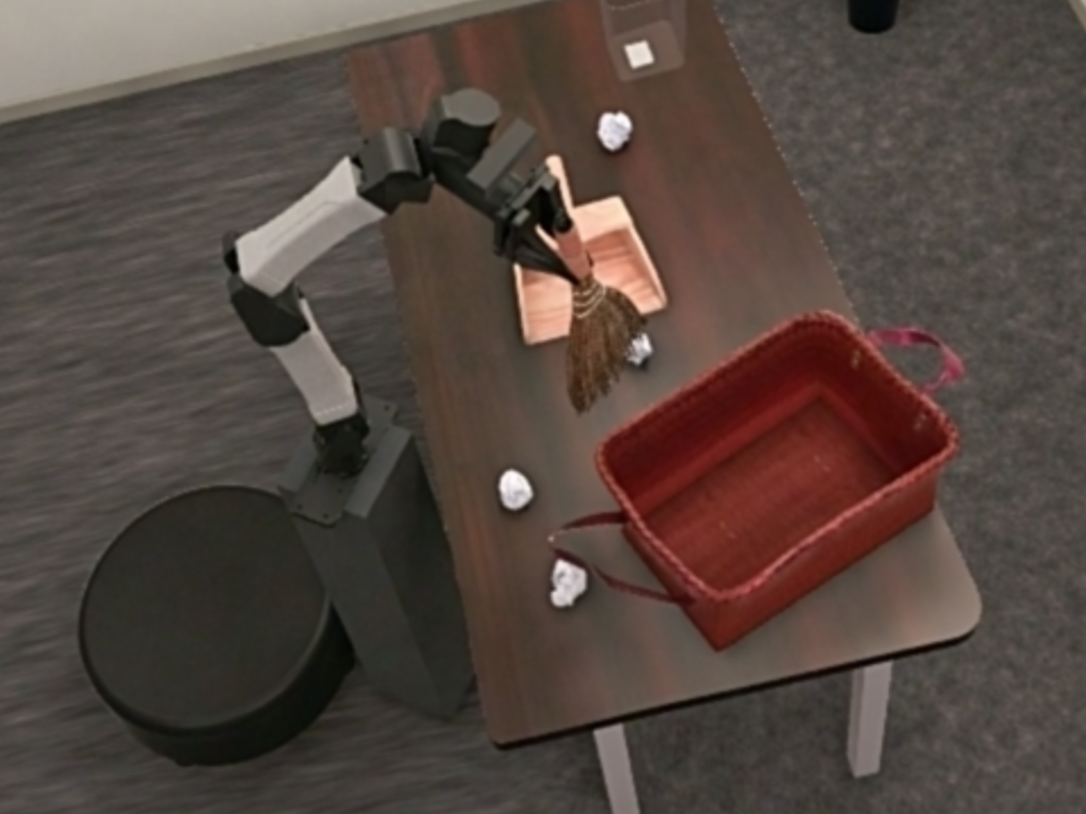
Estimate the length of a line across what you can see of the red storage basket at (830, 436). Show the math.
True size ≈ 29.0 cm
Edges: (701, 374), (835, 575)
Size in the image = √((835 − 701)² + (575 − 374)²) = 242 px
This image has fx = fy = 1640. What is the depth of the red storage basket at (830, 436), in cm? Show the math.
Distance = focal length × true size / size in the image = 1640 × 29.0 / 242 = 196.5 cm
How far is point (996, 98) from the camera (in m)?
3.36
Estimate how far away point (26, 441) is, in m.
3.22
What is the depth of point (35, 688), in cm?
289.1
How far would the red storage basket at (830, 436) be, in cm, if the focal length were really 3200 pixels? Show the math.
Distance = focal length × true size / size in the image = 3200 × 29.0 / 242 = 383.5 cm
